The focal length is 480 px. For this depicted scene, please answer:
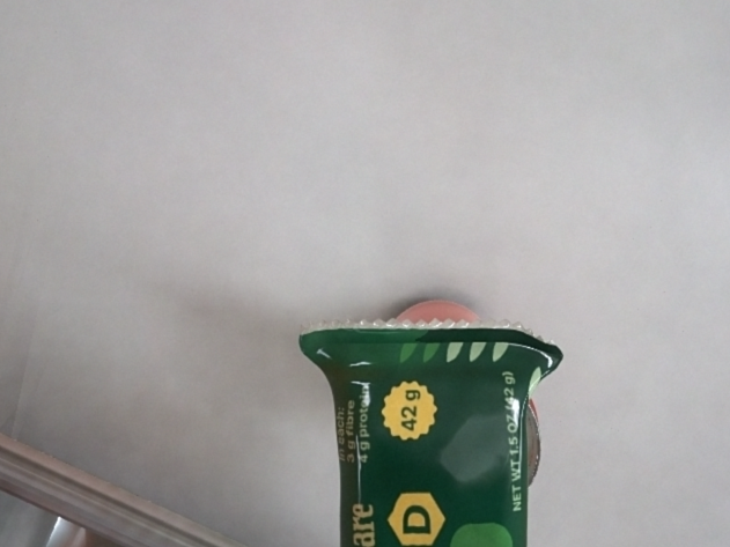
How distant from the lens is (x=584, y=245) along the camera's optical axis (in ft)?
0.770

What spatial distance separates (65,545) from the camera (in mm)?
410

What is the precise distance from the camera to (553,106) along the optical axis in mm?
229

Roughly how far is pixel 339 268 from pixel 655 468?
0.196 meters

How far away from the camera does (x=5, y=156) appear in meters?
0.262

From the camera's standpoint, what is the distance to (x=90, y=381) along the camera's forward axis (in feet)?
0.888

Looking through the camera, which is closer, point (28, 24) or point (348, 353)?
point (348, 353)

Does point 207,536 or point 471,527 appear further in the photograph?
point 207,536

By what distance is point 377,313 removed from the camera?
25.0cm

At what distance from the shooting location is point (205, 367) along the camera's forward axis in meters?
0.263

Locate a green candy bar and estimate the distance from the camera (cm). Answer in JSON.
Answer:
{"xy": [459, 526], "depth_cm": 9.4}

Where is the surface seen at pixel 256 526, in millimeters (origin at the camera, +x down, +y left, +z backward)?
(135, 56, -270)

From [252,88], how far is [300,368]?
0.145m

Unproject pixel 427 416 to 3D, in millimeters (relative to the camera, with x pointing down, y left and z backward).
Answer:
(28, -13, -96)

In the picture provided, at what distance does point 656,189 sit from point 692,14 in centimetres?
8.7

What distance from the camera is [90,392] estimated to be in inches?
10.68

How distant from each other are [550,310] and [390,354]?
0.548 feet

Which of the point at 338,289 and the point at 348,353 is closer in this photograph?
the point at 348,353
